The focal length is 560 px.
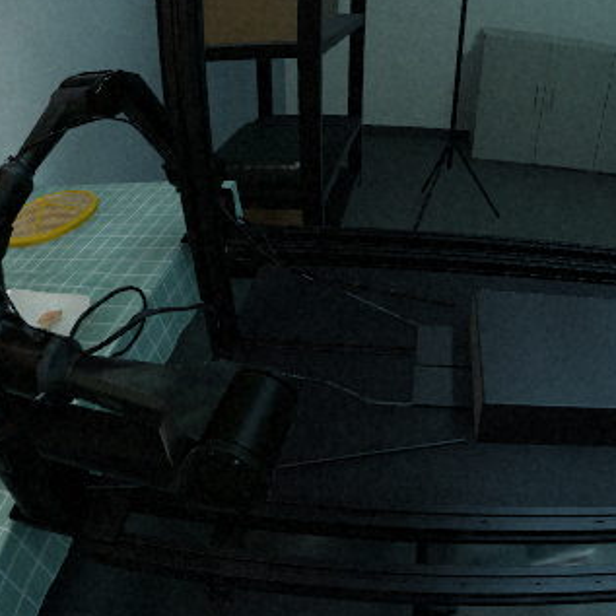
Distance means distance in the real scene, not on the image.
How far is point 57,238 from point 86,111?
1.765 ft

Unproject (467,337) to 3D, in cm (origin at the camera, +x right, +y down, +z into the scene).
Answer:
(22.9, 4.2, 77.6)

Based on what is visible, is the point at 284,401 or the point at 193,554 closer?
the point at 284,401

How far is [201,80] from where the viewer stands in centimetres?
60.7

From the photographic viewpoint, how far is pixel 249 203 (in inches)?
81.28

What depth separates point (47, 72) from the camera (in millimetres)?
1368

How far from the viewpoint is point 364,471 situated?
605 millimetres

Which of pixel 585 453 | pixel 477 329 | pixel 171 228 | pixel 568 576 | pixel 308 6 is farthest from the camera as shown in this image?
pixel 308 6

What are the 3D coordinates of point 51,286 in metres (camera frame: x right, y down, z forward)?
(-0.480, -0.044, 0.967)

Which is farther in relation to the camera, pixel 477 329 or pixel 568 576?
pixel 477 329

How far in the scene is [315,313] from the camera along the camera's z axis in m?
0.860

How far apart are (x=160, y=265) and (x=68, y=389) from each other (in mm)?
605

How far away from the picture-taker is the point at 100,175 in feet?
5.671

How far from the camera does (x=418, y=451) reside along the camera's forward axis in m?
0.620

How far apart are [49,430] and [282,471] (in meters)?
0.271

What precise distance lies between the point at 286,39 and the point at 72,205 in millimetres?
954

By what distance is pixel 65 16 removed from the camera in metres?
1.379

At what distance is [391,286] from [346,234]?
16.3cm

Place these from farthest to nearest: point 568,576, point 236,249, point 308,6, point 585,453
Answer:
point 308,6 → point 236,249 → point 585,453 → point 568,576

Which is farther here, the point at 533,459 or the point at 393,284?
the point at 393,284

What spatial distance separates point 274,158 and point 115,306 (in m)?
1.273

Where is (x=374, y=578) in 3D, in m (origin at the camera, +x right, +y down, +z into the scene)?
(0.052, 0.251, 0.475)

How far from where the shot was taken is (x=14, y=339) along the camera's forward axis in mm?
415
